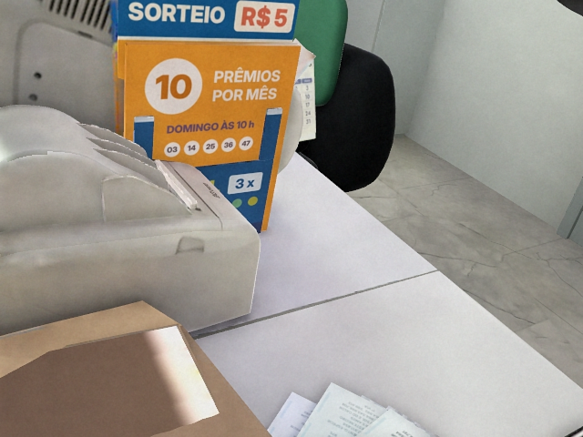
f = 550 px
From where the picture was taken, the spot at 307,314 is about 0.591 m away.
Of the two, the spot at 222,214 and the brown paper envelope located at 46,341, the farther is the spot at 222,214.
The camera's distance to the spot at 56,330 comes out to 0.417 m.
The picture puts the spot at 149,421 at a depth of 0.368 m.
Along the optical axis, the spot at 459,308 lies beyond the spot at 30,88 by 0.155 m.
